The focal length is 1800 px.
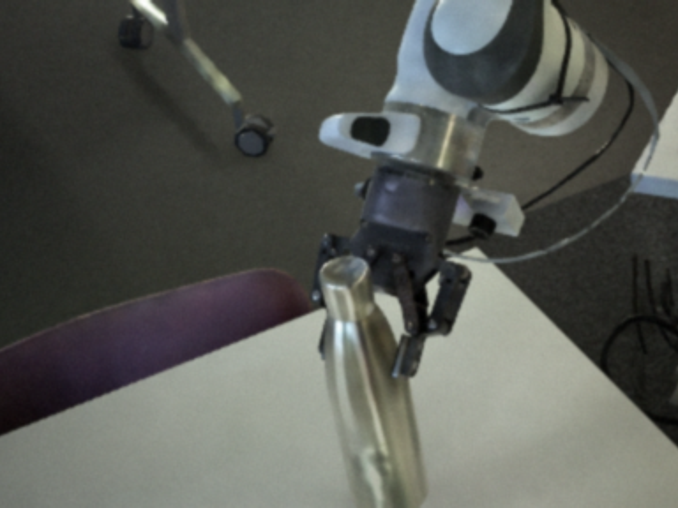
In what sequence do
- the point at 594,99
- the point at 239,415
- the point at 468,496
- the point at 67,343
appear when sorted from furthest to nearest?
1. the point at 67,343
2. the point at 239,415
3. the point at 468,496
4. the point at 594,99

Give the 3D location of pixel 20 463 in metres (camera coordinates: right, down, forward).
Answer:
(-0.307, 0.202, 1.740)

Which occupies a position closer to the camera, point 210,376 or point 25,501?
point 25,501

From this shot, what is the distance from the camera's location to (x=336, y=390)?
1482mm

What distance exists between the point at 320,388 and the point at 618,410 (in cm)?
29.3

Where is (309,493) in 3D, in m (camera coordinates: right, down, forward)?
(-0.027, 0.219, 1.649)

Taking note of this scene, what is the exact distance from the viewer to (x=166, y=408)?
177.6 centimetres

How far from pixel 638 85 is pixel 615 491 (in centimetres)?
36.9

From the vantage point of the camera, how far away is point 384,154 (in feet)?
4.86

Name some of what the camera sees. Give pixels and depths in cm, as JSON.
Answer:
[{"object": "silver metal bottle", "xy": [384, 470], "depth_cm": 151.7}]

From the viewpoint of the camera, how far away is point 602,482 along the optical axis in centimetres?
160.6

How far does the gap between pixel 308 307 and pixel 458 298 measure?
0.46m

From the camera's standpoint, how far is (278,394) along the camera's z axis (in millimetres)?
1770

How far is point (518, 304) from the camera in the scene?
1.83 meters

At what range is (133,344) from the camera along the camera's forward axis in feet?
6.31

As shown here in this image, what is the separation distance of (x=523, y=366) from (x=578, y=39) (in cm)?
43.1

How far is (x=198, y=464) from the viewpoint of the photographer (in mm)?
1702

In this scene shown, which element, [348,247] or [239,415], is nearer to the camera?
[348,247]
